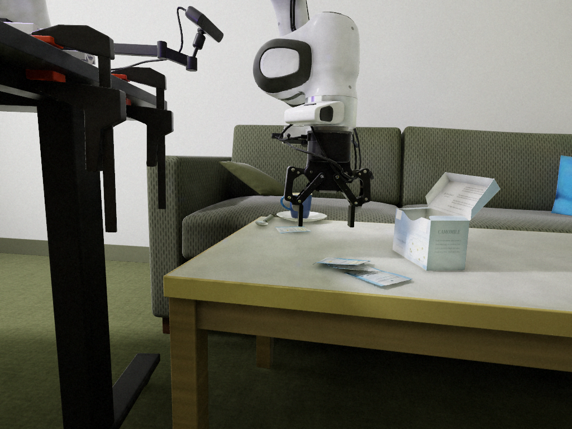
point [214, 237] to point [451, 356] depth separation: 26.9 in
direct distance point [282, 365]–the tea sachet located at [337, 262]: 26.1 in
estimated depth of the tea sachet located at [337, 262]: 22.8 in
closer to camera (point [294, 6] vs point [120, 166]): Point [294, 6]
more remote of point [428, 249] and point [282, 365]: Point [282, 365]
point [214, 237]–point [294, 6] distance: 28.5 in
